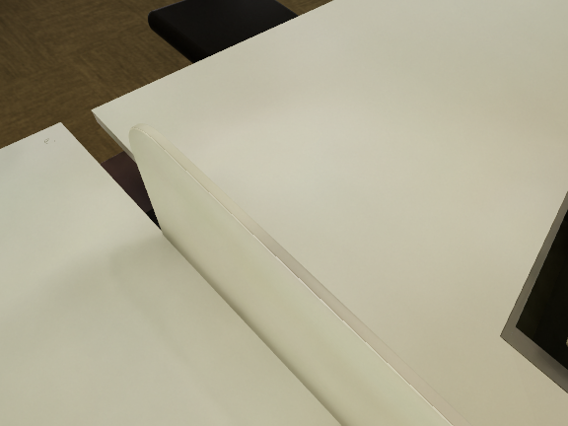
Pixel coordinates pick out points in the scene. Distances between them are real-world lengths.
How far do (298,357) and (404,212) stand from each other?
0.913ft

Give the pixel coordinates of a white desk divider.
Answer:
(279,319)

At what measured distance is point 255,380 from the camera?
0.314 meters

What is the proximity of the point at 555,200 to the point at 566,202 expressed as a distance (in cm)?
1.8

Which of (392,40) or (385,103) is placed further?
(392,40)

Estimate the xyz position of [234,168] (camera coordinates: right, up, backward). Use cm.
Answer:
(-7.3, 6.5, -44.1)

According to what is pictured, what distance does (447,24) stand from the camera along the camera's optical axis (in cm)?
74.9

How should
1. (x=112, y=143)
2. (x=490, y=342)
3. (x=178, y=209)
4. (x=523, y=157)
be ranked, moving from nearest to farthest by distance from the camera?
1. (x=178, y=209)
2. (x=490, y=342)
3. (x=523, y=157)
4. (x=112, y=143)

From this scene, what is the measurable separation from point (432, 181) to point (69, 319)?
0.519 m

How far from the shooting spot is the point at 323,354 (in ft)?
0.687

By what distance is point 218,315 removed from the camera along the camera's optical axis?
340mm

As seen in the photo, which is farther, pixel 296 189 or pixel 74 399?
pixel 296 189

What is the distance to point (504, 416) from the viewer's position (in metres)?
0.333

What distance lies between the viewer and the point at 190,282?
352 mm

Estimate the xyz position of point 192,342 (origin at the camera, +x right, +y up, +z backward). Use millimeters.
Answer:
(-97, -139, -322)

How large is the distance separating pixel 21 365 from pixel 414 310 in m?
0.426

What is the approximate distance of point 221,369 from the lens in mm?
314

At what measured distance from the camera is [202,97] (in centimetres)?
50.2
